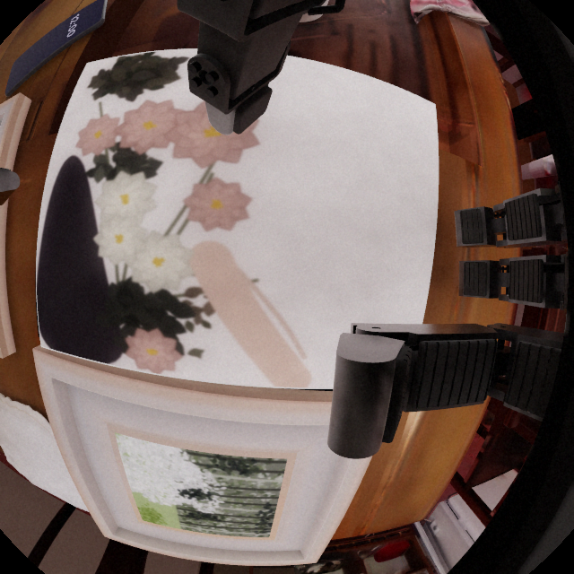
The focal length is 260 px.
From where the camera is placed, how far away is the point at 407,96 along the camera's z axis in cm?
12.8

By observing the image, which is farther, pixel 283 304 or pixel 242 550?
pixel 242 550

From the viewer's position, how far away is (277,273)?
0.132 metres

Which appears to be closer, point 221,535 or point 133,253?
point 133,253

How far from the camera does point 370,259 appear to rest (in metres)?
0.138

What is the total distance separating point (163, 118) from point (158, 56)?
54 millimetres

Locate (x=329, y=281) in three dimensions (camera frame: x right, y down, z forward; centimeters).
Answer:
(2.3, -0.3, 13.7)

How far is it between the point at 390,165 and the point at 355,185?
0.028 metres

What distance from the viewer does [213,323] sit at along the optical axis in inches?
5.15

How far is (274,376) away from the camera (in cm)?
14.0

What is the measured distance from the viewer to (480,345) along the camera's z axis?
0.060 m

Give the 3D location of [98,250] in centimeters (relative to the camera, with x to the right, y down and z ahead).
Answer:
(-10.5, -2.0, 11.6)

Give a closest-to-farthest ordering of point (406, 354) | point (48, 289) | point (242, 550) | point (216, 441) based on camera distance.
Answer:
point (406, 354) → point (48, 289) → point (216, 441) → point (242, 550)

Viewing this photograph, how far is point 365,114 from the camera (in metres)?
0.126

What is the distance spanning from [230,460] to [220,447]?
0.050 feet

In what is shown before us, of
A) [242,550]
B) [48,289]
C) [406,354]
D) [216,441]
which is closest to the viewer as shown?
[406,354]

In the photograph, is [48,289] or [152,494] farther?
[152,494]

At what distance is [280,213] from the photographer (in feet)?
0.420

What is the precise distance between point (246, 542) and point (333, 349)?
24.8cm

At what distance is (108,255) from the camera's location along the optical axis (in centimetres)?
11.7

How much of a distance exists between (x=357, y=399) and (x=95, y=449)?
0.762 feet

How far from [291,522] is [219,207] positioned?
27.5 cm

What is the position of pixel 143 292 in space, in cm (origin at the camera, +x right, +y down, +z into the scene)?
(-7.6, 0.3, 12.3)
